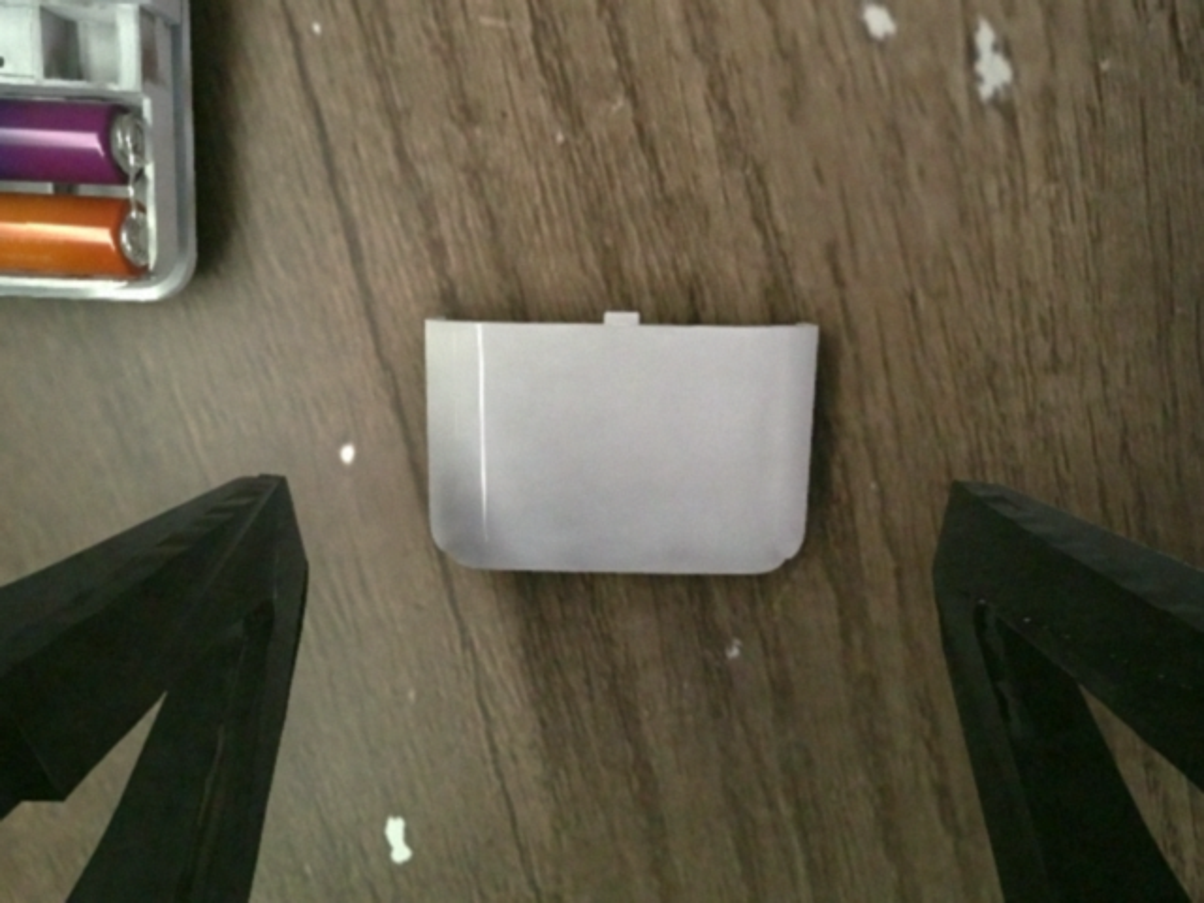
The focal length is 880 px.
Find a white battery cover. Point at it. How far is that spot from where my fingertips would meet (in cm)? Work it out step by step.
Where the fingertips would meet: at (621, 535), depth ≈ 9.8 cm
White battery cover: at (540, 450), depth ≈ 11.9 cm
Ahead = object depth - fingertip depth = 11.9 - 9.8 = 2.1 cm
Right of the fingertips ≈ -1.0 cm
Down from the fingertips ≈ -0.9 cm
Distance = √(ahead² + right² + down²) = √(2.1² + (-1.0)² + (-0.9)²) = 2.5 cm
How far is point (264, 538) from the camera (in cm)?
8.9
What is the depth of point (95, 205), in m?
0.111
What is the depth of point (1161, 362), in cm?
12.9
